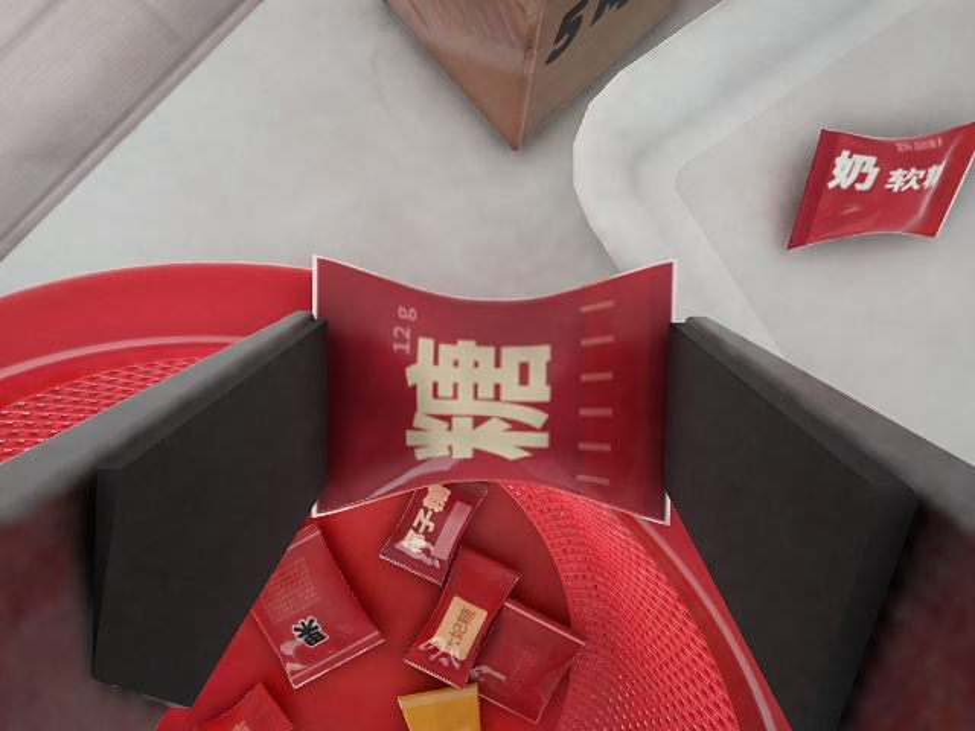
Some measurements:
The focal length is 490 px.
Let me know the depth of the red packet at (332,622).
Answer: 0.23m
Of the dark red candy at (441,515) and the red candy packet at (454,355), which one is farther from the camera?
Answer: The dark red candy
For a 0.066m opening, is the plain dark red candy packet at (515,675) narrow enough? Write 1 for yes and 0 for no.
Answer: 1
